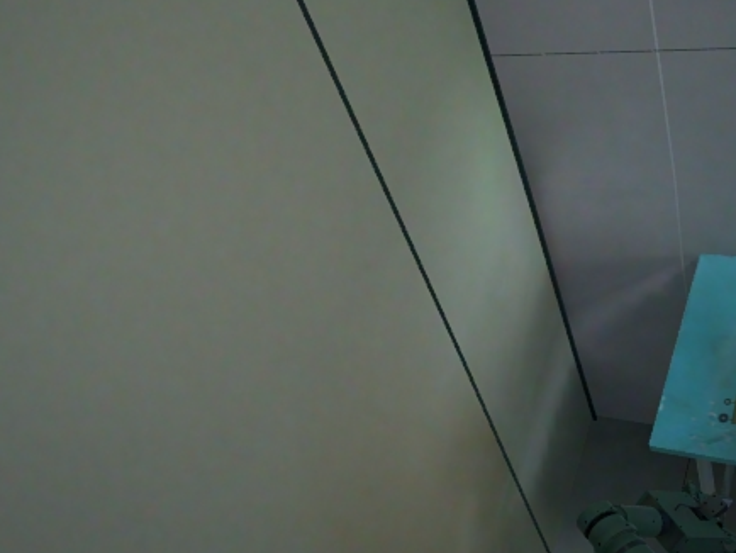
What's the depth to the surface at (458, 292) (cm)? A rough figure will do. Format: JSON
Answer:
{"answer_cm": 179}
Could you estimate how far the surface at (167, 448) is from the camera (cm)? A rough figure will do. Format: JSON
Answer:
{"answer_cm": 108}
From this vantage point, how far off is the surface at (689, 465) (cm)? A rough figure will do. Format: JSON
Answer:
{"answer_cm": 252}
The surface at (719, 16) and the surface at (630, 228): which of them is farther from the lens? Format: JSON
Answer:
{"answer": "surface at (630, 228)"}
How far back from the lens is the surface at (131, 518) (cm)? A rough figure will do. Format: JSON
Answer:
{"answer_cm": 104}
